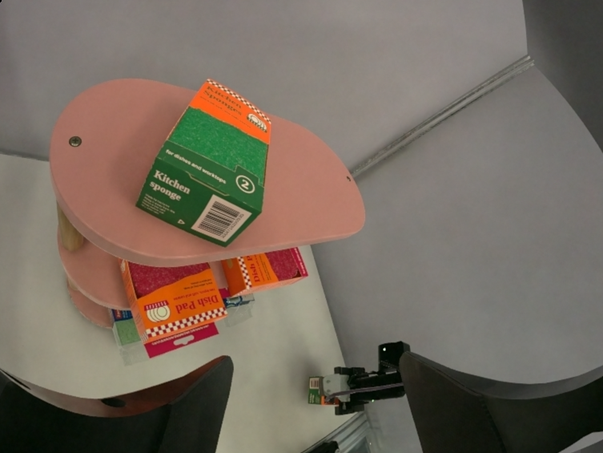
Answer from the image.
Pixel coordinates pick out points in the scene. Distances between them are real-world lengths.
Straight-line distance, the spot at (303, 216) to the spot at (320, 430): 60.5 cm.
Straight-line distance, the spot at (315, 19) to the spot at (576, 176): 67.7 cm.
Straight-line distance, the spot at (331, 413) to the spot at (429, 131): 84.6 cm.
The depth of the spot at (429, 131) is 66.1 cm.
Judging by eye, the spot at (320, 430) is 53.1 cm from the camera.
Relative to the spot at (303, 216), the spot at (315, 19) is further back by 6.7 cm.
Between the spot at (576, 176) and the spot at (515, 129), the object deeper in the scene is the spot at (515, 129).
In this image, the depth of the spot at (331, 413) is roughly 58.5 cm.
